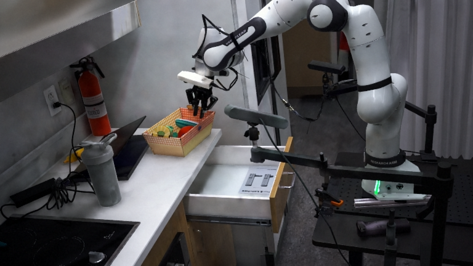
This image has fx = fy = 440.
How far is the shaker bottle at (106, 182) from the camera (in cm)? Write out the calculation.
Real size ≈ 8.0 cm
Opposite edges: (93, 186), (117, 180)
Size in the image = √((117 - 93)² + (186 - 180)²) = 25 px
Depth = focal length · real size / size in the image = 440 · 8.0 / 25 = 140.8 cm
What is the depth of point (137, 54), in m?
1.976
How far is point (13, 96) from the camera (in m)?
1.628
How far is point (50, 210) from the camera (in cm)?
151.1
